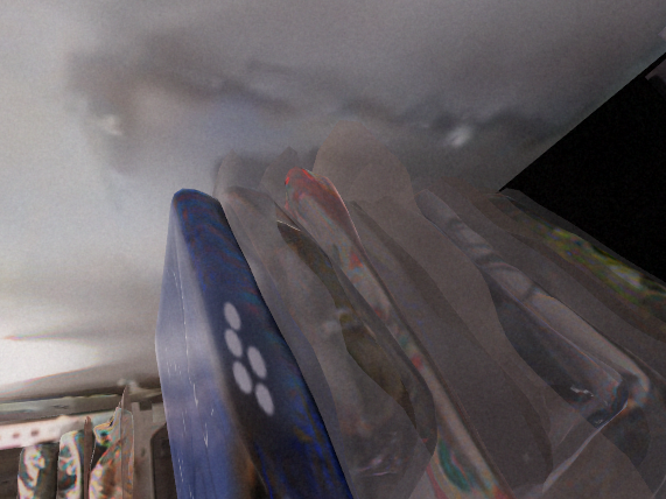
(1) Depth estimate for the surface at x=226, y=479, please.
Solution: Roughly 0.199 meters from the viewpoint.
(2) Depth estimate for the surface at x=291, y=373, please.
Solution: Roughly 0.191 meters from the viewpoint.
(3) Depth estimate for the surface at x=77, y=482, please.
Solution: Roughly 0.635 meters from the viewpoint.
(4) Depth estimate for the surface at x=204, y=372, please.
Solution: Roughly 0.225 meters from the viewpoint.
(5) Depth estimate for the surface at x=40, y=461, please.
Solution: Roughly 0.654 meters from the viewpoint.
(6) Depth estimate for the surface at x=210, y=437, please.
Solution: Roughly 0.222 meters from the viewpoint.
